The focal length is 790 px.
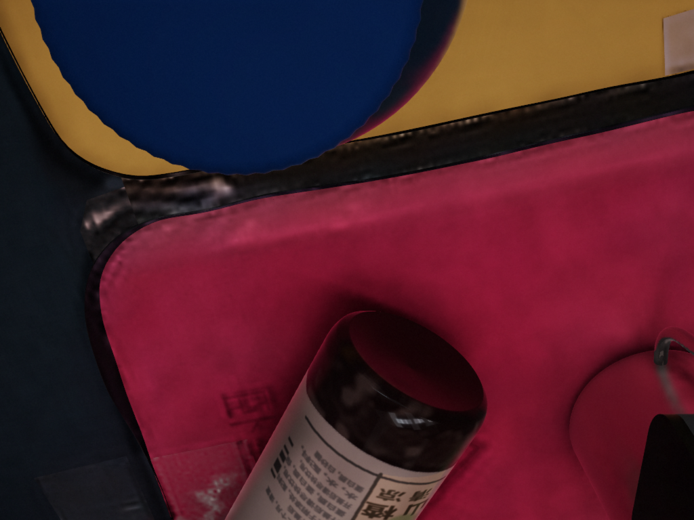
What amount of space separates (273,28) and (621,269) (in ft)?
0.90

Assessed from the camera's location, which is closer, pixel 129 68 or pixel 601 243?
pixel 129 68

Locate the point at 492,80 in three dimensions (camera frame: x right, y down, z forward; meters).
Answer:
(0.053, -0.066, 0.290)

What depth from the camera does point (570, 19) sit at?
0.28 meters

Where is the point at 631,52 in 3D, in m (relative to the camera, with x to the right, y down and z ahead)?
(0.103, -0.075, 0.286)

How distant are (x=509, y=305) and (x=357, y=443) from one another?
0.09 meters

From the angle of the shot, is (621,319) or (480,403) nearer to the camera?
(480,403)

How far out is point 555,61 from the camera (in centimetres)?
28.7

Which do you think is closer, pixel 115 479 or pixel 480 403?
pixel 480 403

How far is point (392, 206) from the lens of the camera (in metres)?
0.31

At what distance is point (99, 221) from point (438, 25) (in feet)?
0.78

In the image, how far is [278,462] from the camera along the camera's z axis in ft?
0.99

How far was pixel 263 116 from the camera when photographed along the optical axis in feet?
0.27

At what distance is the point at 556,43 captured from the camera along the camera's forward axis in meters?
0.28

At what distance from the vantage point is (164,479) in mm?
369

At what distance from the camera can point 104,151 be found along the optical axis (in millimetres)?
301
